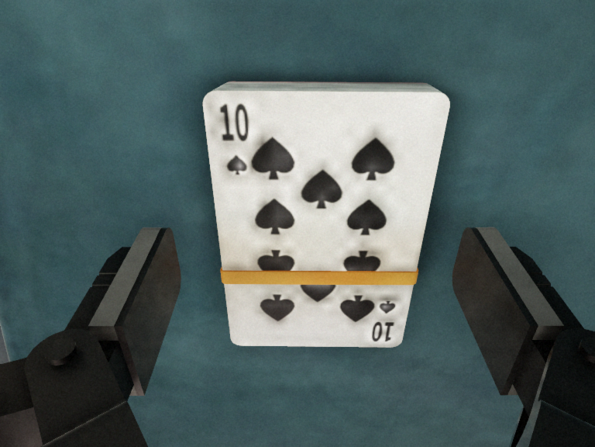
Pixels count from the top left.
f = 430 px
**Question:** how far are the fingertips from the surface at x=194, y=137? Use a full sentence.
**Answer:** The gap between the jaw tips and the surface at x=194, y=137 is about 4.7 cm.

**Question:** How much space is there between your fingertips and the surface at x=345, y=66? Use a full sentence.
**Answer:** The surface at x=345, y=66 is located 4.9 cm from the end effector's fingertips.

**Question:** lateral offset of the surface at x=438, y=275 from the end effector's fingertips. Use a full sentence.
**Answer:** The arm's lateral step to align the jaws with the surface at x=438, y=275 is 4.4 cm right.

